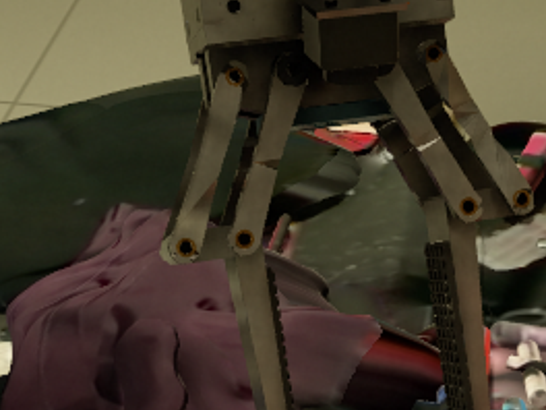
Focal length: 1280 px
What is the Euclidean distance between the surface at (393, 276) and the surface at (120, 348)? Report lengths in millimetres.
Approx. 195 mm
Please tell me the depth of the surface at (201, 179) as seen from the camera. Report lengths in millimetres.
Approx. 396 mm
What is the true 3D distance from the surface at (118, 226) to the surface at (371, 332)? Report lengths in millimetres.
Approx. 182 mm
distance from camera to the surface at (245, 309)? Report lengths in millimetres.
Approx. 400 mm
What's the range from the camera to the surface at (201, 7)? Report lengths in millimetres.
Approx. 393 mm
